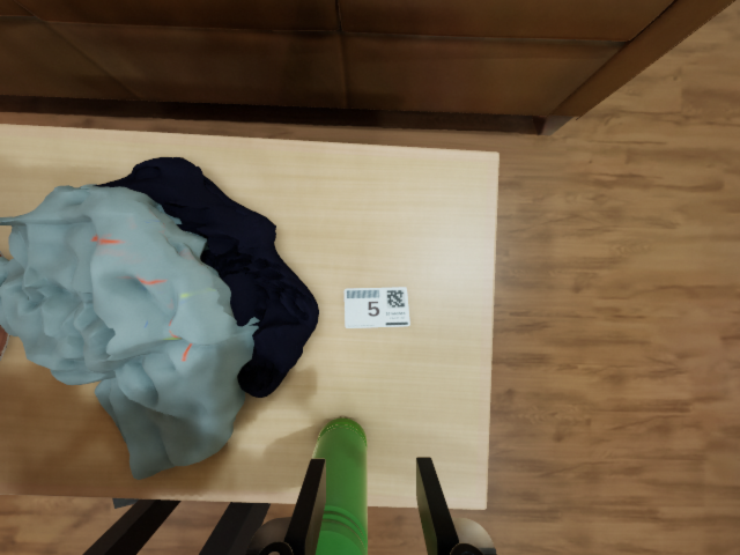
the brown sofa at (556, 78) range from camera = 56.0 cm
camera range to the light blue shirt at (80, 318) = 21.5 cm
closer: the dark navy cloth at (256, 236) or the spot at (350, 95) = the dark navy cloth at (256, 236)
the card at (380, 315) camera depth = 31.8 cm
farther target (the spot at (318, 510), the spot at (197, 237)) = the spot at (197, 237)
